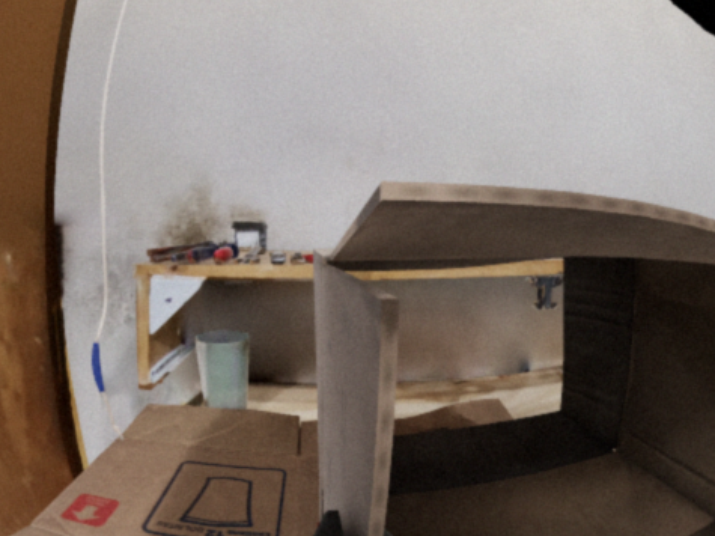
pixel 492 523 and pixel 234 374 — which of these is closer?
pixel 492 523

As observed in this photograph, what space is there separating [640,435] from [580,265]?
19.9 centimetres

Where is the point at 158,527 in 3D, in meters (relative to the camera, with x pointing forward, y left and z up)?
(0.323, 0.181, -0.256)

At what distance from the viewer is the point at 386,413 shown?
2.58 inches

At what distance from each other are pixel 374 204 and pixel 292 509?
0.418 metres

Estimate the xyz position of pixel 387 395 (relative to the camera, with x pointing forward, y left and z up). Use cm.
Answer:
(6.5, -0.5, -2.0)

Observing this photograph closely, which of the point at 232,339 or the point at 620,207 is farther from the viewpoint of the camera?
the point at 232,339

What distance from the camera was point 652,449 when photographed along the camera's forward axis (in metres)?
0.319

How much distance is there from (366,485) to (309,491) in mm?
416

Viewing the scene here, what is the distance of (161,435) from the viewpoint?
20.14 inches

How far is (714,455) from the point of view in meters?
0.241

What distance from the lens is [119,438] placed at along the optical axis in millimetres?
483

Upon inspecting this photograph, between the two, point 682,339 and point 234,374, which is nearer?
point 682,339

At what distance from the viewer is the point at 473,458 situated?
15.62 inches

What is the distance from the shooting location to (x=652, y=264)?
33.6cm

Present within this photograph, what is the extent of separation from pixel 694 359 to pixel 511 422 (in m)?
0.231

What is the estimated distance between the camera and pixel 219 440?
524mm
